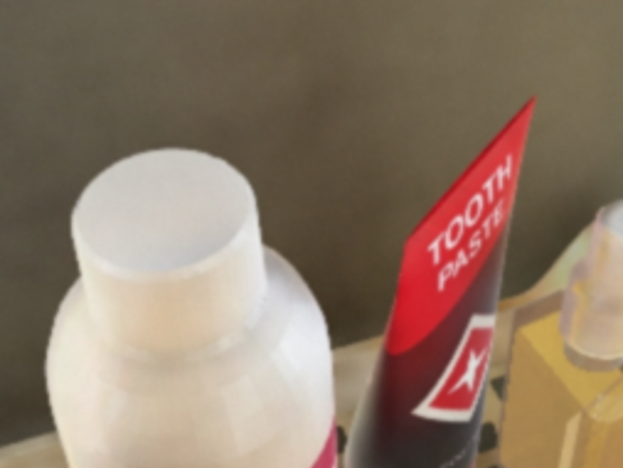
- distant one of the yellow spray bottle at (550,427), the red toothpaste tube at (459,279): yellow spray bottle
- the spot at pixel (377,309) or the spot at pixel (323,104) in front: spot at pixel (323,104)
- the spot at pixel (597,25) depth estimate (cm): 32.0
